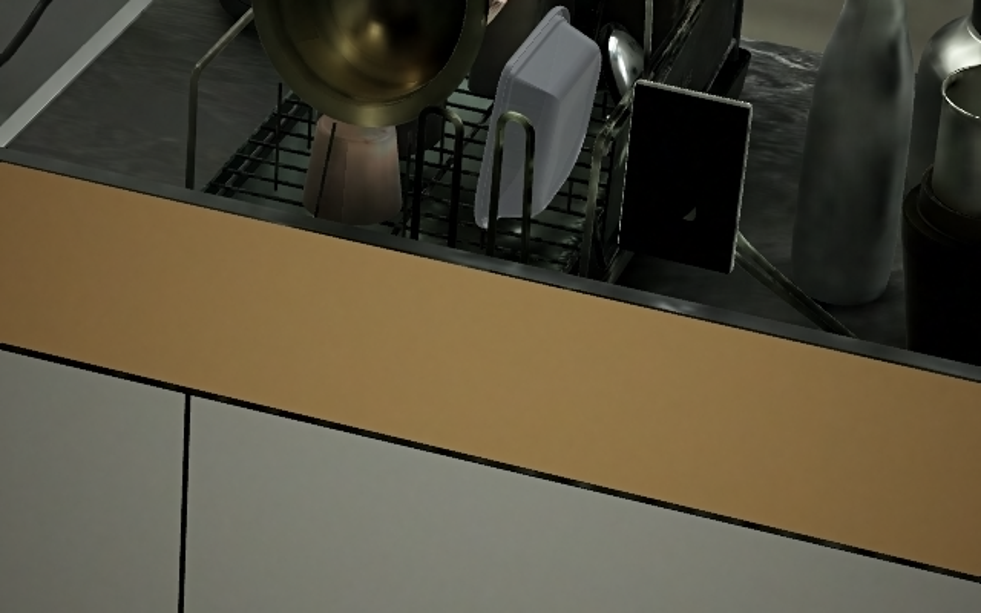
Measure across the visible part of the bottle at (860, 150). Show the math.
True size ≈ 6.9 cm
Endpoints: (804, 143), (907, 157)
Apparent size = √((907 − 804)² + (157 − 143)²) = 104 px
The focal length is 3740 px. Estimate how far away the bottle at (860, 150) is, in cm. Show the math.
Depth = focal length × true size / apparent size = 3740 × 6.9 / 104 = 248.1 cm
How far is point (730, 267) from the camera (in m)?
2.29
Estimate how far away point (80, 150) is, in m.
2.67
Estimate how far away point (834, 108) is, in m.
2.48
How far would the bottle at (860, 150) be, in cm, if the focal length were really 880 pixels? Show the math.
Depth = focal length × true size / apparent size = 880 × 6.9 / 104 = 58.4 cm
